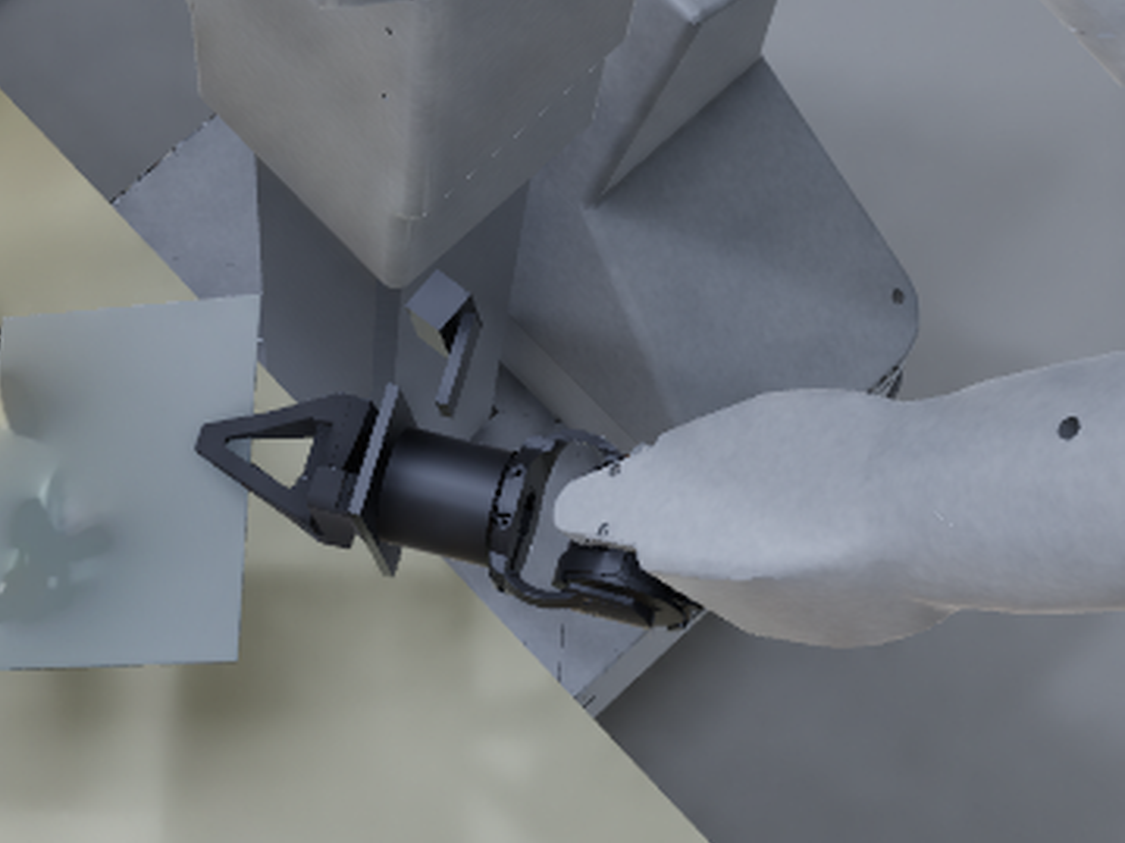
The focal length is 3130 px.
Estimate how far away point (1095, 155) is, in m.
2.583
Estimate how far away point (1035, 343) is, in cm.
252.8
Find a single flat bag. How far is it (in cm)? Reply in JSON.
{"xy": [76, 399], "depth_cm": 155.0}
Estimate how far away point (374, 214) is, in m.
1.617
